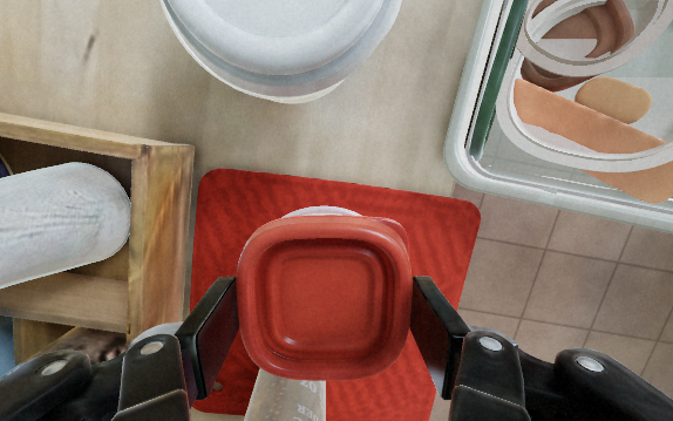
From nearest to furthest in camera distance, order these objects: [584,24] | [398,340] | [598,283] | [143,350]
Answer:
[143,350] < [398,340] < [584,24] < [598,283]

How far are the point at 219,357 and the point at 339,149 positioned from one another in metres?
0.137

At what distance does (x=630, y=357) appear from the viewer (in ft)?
4.267

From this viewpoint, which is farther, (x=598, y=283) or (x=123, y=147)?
(x=598, y=283)

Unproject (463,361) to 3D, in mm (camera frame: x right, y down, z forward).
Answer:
(28, 34, 67)

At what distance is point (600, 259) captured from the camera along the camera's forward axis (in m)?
1.204

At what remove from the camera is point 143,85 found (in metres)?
0.180

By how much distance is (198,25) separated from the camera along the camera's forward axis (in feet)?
0.331

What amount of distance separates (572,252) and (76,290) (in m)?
1.483

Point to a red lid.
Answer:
(334, 323)

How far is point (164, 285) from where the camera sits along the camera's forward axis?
0.577 feet

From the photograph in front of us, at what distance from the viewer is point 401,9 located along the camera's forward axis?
7.03 inches

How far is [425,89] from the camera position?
0.617ft

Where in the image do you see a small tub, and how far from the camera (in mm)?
(573, 53), 224 mm

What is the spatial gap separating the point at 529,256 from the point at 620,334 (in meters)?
0.555

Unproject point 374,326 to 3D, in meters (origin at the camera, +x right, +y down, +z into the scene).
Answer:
(0.015, 0.046, 0.119)

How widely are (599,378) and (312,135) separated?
167 mm

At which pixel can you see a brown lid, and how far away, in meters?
(607, 29), 0.215 meters

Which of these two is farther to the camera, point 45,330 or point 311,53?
point 45,330

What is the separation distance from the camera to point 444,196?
0.663 ft
